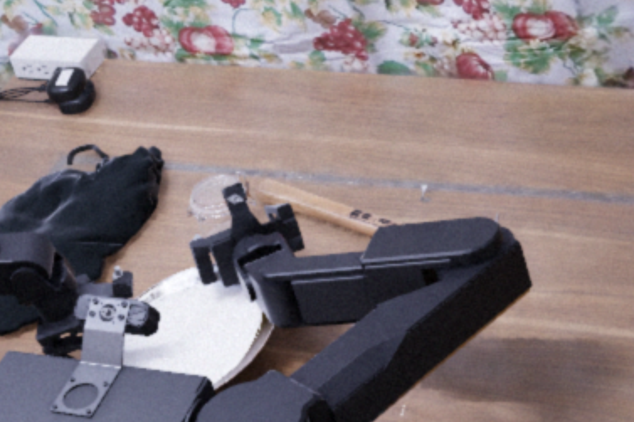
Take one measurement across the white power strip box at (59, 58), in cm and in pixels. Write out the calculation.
Physical size ≈ 15.8 cm
Edge pixels: (10, 58), (103, 58)
Apparent size = 103 − 10 = 93 px
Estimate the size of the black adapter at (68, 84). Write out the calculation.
Physical size ≈ 6.2 cm
Edge pixels: (47, 84), (85, 84)
Apparent size = 85 − 47 = 38 px
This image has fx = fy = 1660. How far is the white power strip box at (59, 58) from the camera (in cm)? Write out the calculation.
Depth = focal length × physical size / apparent size = 1660 × 15.8 / 93 = 282.0 cm
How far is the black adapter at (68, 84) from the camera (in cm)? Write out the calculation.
Depth = focal length × physical size / apparent size = 1660 × 6.2 / 38 = 270.8 cm
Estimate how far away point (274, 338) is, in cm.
220.2
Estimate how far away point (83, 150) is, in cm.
258.7
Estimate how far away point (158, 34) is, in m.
2.767
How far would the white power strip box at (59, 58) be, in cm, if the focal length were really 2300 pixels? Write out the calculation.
Depth = focal length × physical size / apparent size = 2300 × 15.8 / 93 = 390.8 cm
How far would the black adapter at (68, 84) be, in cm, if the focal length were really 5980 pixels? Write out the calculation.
Depth = focal length × physical size / apparent size = 5980 × 6.2 / 38 = 975.7 cm
